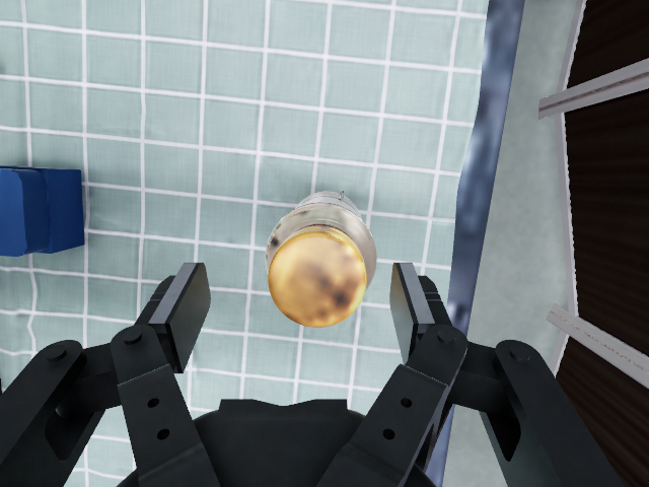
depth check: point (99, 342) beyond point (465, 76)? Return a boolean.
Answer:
true
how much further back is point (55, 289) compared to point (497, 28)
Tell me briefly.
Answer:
Approximately 4.4 cm.
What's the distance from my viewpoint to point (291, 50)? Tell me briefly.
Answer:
Maybe 29.7 cm.
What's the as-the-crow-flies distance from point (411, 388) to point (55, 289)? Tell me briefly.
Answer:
35.4 cm or so.
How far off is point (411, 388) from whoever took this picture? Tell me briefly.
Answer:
Around 8.9 cm.
